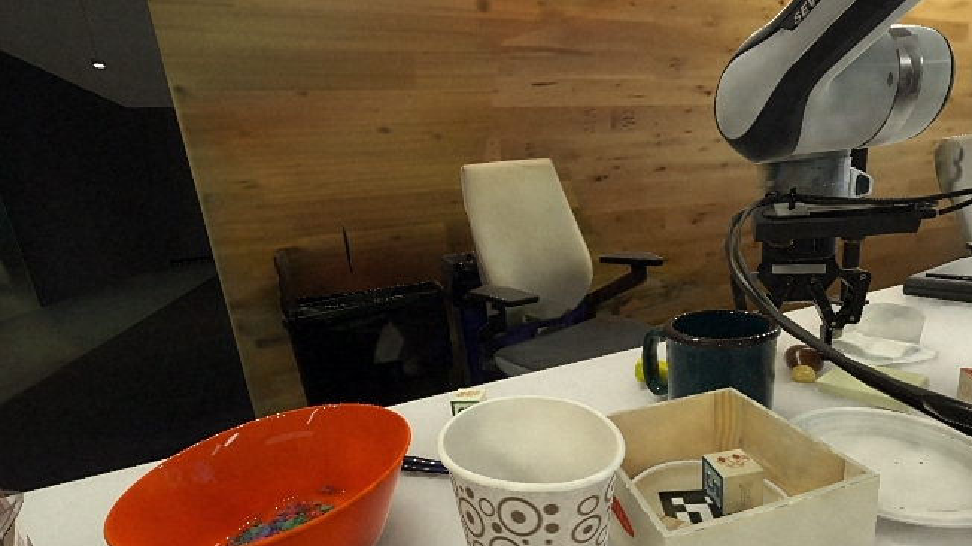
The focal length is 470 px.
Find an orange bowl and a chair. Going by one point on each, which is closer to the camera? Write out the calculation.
Orange bowl: pixel (319, 482), depth ≈ 39.4 cm
Chair: pixel (544, 252), depth ≈ 163.5 cm
Comparison: 39.4 < 163.5
Answer: orange bowl
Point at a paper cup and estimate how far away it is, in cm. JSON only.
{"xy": [556, 479], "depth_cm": 27.3}
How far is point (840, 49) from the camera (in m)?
0.306
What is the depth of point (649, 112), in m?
2.234
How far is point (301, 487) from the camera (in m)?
0.390
